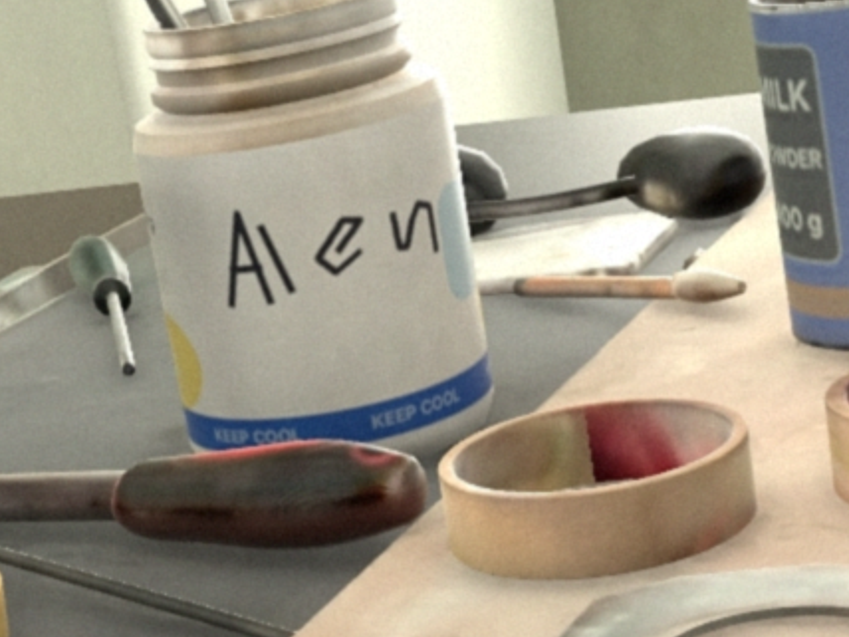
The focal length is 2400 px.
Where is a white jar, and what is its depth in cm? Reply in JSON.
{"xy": [237, 159], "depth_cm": 74.5}
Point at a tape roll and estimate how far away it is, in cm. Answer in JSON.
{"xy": [506, 459], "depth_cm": 68.8}
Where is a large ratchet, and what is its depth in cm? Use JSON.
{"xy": [383, 493], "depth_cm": 68.7}
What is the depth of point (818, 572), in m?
0.590
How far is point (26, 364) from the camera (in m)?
1.031
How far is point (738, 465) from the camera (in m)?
0.631
